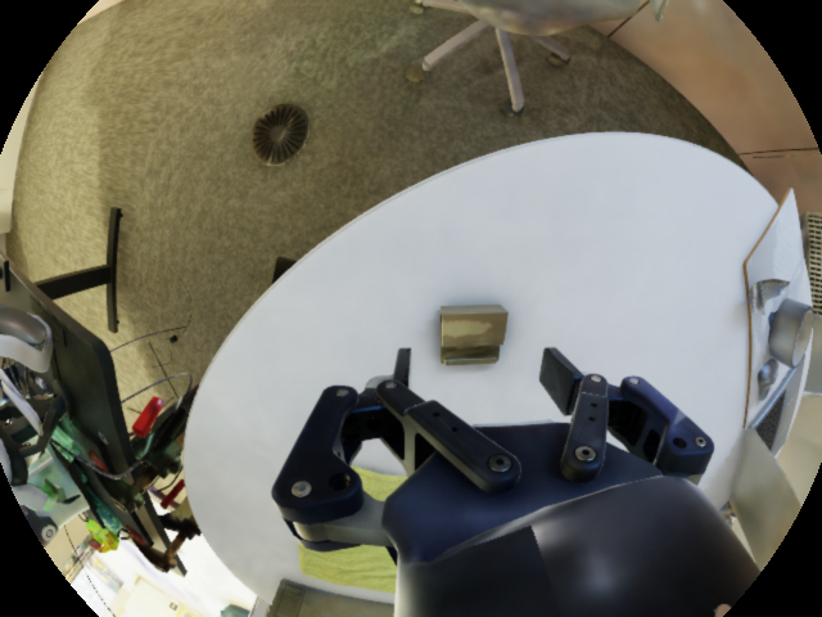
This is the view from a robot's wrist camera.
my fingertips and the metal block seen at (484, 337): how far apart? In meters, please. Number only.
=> 0.032
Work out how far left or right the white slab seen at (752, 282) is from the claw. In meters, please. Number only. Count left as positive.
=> -0.344
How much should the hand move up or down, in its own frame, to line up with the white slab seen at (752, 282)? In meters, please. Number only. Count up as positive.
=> 0.051
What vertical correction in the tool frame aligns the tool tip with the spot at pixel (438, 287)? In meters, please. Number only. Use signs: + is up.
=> 0.030
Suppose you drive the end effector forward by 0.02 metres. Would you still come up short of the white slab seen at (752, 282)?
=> yes
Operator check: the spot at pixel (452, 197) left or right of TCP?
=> left
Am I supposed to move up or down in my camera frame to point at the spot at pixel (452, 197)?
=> up
